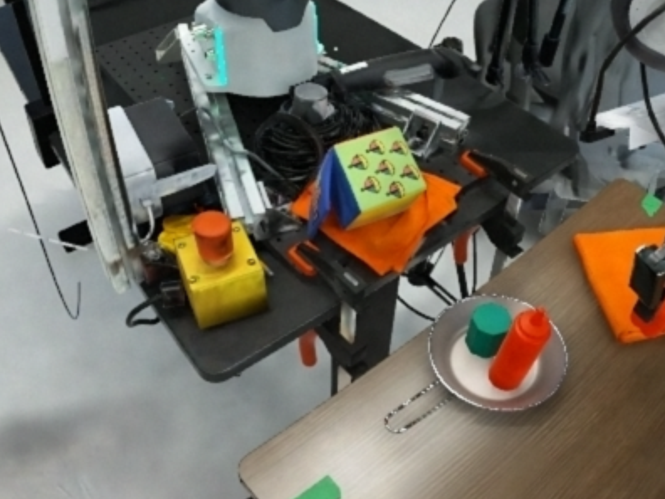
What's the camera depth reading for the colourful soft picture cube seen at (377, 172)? Close to 63.5 cm.
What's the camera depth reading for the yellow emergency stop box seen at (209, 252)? Close to 59.0 cm.
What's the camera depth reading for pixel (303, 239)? Close to 69.8 cm.
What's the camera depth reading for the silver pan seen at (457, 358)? Close to 61.2 cm.
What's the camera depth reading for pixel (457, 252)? Close to 89.8 cm.
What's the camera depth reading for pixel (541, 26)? Close to 102.6 cm.
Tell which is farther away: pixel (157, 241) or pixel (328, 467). I think pixel (157, 241).
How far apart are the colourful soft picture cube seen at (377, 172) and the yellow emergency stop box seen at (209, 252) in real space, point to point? Best guess: 18.3 cm.
